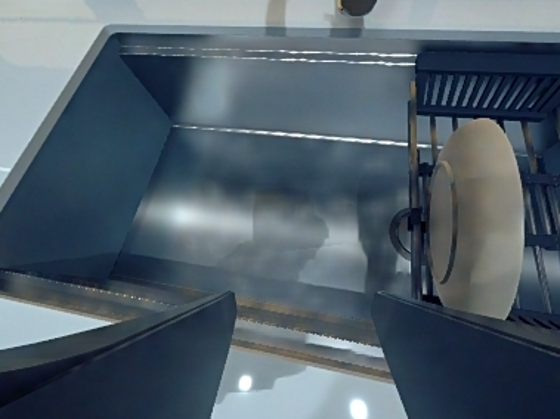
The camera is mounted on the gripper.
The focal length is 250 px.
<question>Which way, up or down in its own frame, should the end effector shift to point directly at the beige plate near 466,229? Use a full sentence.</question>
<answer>To aim directly at the beige plate near 466,229, the end effector must shift, in its own frame, down.</answer>
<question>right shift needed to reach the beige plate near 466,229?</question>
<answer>yes</answer>
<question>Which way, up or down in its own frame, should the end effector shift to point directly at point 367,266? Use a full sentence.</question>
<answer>In the gripper frame, pointing straight at point 367,266 requires the gripper to move down.</answer>
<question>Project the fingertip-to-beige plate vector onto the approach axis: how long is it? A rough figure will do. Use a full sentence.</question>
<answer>For the fingertips to be even with the beige plate, the arm must advance 8 cm.</answer>
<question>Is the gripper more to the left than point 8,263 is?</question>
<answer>no</answer>
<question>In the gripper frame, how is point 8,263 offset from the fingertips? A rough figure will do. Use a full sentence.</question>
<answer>The hand-frame displacement from the fingertips to point 8,263 is 37 cm left, 15 cm down and 18 cm forward.</answer>
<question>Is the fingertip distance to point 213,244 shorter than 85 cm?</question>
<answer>yes</answer>
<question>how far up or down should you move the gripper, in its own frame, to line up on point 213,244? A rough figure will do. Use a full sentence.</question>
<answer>The gripper's vertical error to point 213,244, expressed in its own frame, is 24 cm down.</answer>
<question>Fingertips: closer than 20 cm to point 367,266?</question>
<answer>no</answer>
